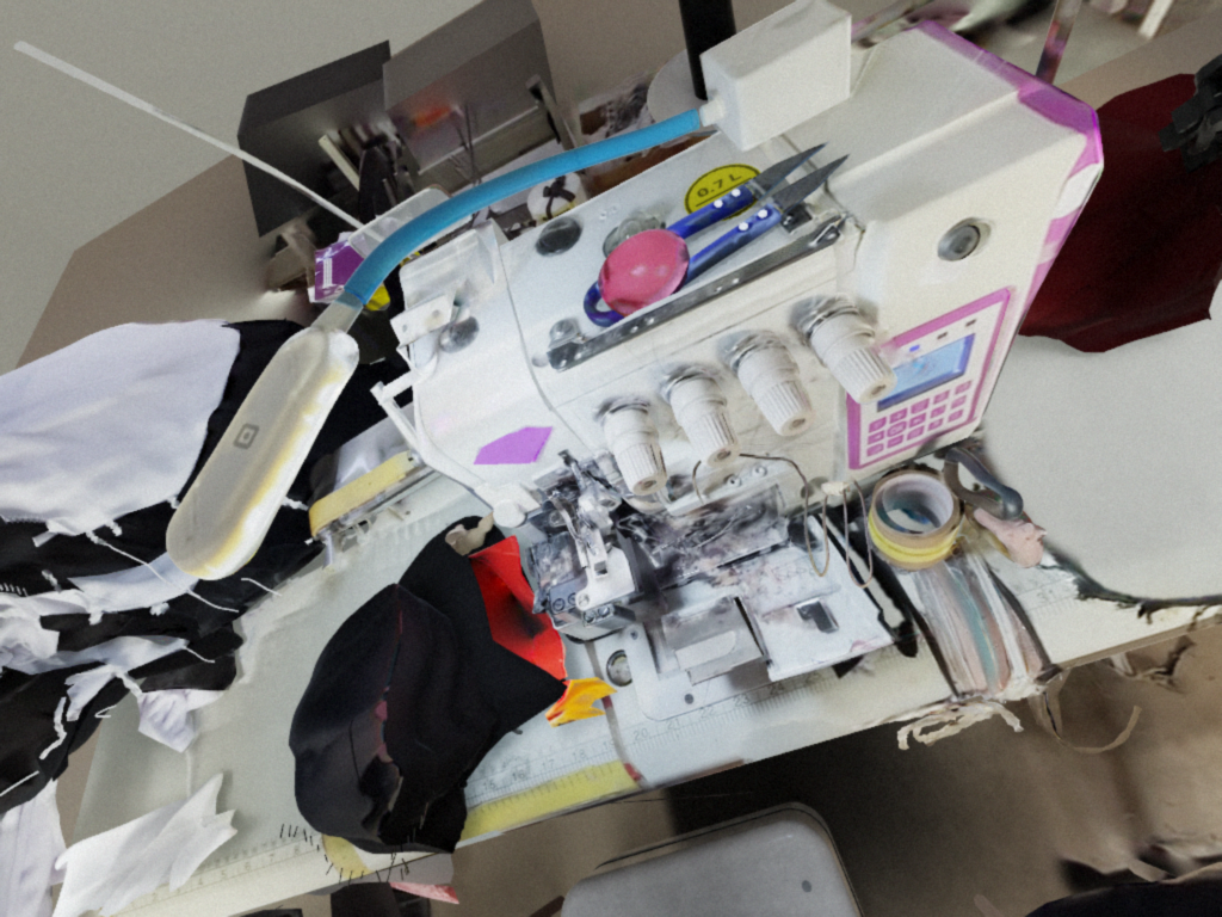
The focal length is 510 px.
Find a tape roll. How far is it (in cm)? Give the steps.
Pixel: (900, 548)
Edges: (870, 503), (958, 532)
Size in the image = sqrt((958 - 870)^2 + (532 - 503)^2) = 93 px
Real size ≈ 5.5 cm
Distance = focal length * real size / size in the image = 510 * 5.5 / 93 = 30.2 cm
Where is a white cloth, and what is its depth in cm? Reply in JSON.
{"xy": [134, 866], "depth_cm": 41.0}
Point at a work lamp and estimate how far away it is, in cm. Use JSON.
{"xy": [288, 386], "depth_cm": 15.2}
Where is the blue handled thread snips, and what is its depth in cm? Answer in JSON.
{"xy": [618, 283], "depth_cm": 20.5}
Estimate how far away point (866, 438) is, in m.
0.287
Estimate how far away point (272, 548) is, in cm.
46.1
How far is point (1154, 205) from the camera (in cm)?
27.5
